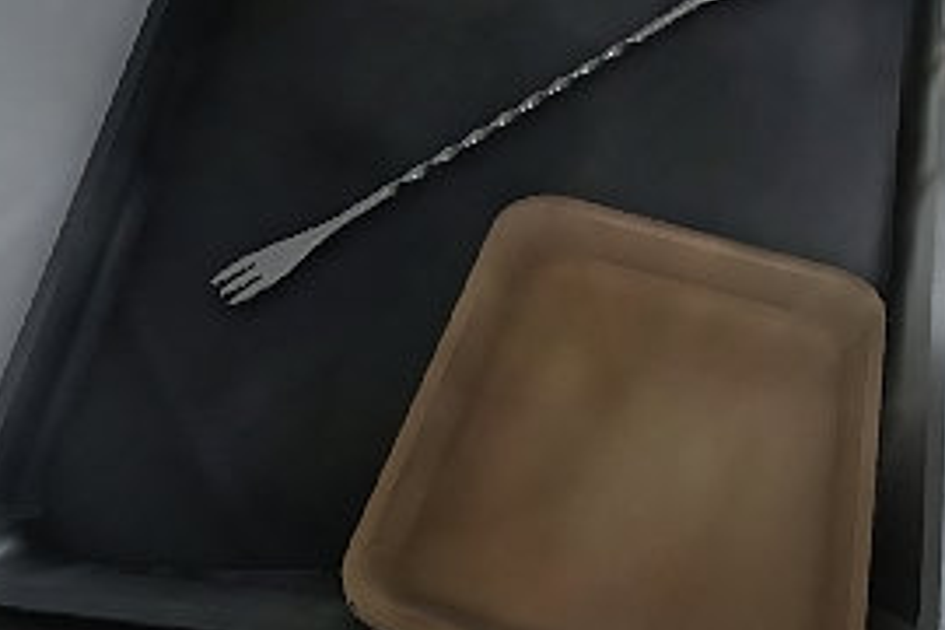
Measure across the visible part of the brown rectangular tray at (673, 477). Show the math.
Actual size ≈ 15.8 cm
Edges: (424, 381), (871, 552)
Size in pixels = √((871 − 424)² + (552 − 381)²) = 479 px
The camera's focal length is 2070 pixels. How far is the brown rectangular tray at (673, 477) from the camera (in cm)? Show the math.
Distance = focal length × actual size / size in pixels = 2070 × 15.8 / 479 = 68.3 cm
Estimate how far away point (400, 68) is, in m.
0.803
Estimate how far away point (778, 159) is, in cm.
78.3
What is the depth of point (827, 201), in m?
0.772
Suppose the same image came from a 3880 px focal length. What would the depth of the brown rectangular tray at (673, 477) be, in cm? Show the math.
Distance = focal length × actual size / size in pixels = 3880 × 15.8 / 479 = 128.0 cm
